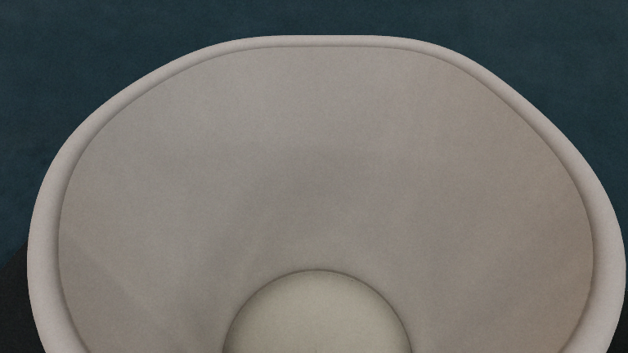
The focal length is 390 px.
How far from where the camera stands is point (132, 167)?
0.067 meters

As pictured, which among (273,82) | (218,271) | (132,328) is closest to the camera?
(132,328)

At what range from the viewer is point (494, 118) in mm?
67

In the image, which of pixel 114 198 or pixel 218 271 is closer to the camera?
pixel 114 198

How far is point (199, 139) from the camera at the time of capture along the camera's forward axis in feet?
0.261

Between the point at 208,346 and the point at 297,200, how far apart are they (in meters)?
0.043

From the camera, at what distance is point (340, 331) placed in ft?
0.380

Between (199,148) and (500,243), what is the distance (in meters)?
0.060

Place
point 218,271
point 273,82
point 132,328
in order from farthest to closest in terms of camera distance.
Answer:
point 218,271, point 273,82, point 132,328

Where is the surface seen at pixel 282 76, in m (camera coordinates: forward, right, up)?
(0.080, -0.006, 0.021)

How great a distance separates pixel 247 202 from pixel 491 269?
0.057 metres

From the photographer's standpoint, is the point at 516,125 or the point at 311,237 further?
the point at 311,237

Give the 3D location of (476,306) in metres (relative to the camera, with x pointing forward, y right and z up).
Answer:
(0.075, 0.031, -0.025)

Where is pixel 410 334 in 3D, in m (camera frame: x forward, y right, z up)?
(0.110, 0.027, -0.045)

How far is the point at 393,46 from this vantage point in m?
0.076

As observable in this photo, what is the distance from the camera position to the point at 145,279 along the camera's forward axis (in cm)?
7.0

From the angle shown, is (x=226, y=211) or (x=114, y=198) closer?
(x=114, y=198)

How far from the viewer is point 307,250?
0.394 ft

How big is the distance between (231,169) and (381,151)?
3.5 centimetres

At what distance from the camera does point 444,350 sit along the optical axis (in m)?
0.087

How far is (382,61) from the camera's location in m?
0.078
